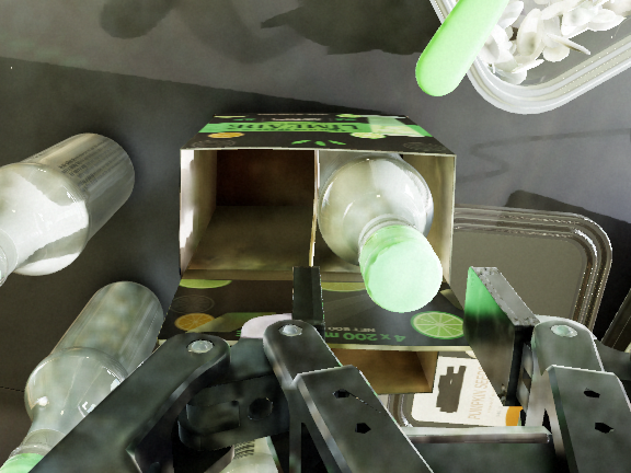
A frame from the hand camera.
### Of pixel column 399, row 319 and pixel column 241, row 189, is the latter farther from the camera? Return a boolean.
true

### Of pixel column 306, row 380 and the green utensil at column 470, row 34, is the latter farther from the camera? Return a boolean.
true

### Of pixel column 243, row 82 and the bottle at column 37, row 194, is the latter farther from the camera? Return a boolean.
false

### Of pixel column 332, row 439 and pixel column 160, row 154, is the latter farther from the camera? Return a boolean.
true

